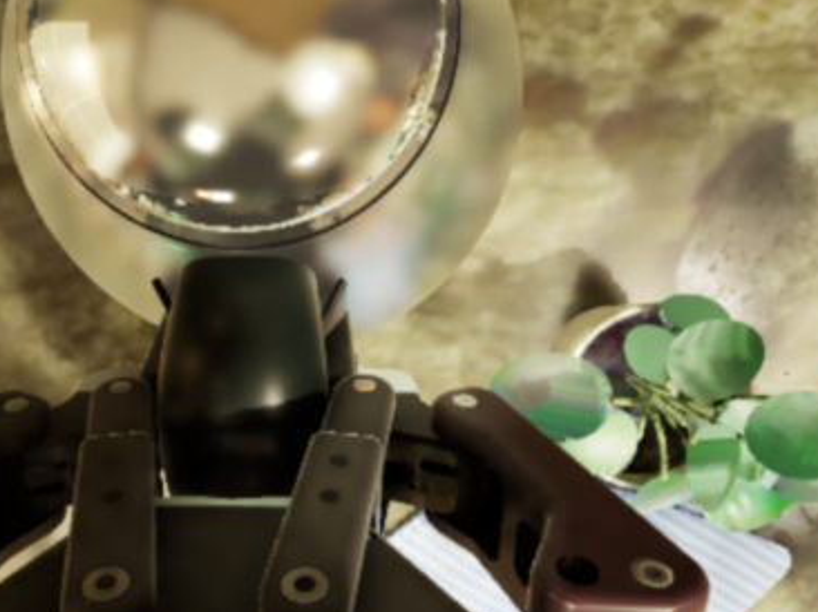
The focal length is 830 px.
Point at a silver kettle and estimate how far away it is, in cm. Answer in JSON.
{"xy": [253, 39], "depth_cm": 12.9}
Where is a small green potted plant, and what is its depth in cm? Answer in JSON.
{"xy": [676, 365], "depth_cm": 26.9}
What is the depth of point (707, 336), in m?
0.263
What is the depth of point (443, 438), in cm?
15.2
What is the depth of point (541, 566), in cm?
11.4
